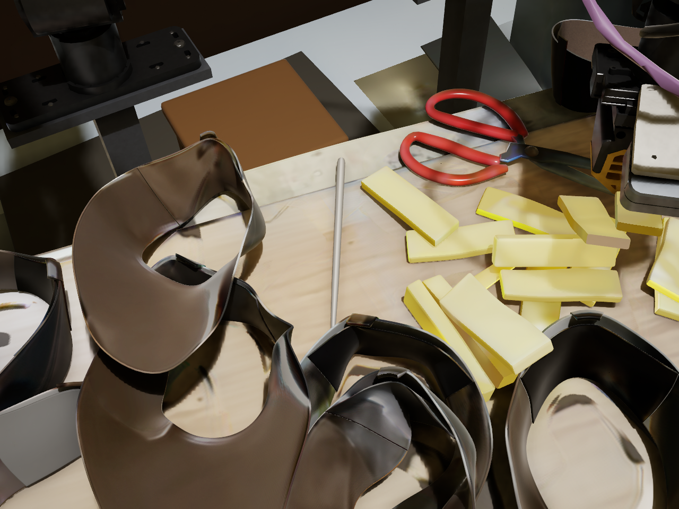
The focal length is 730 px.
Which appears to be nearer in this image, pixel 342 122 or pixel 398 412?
pixel 398 412

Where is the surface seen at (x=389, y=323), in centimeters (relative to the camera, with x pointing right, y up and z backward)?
(3.4, -4.6, -49.2)

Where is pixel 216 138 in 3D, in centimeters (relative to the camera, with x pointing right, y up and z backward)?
(-10.6, 10.0, -62.7)

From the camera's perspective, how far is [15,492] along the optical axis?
0.489 metres

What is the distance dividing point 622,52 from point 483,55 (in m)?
0.656

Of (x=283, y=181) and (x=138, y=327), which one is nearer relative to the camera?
(x=138, y=327)

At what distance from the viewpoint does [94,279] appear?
49.1 centimetres

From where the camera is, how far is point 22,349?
48.7 cm

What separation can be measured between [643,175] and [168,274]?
0.329m

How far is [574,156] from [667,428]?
0.268 meters

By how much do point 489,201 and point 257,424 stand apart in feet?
0.961

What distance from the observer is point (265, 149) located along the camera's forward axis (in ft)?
3.659

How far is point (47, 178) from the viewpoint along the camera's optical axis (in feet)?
4.884

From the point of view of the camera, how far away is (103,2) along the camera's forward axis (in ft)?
2.056

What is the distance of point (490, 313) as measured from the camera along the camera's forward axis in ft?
1.666

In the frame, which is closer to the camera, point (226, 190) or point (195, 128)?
point (226, 190)

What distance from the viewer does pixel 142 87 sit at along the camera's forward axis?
73.3 cm

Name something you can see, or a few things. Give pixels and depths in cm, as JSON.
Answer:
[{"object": "red handled scissors", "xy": [557, 161], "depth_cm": 64.7}, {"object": "yellow foam strip", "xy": [584, 221], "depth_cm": 57.0}]
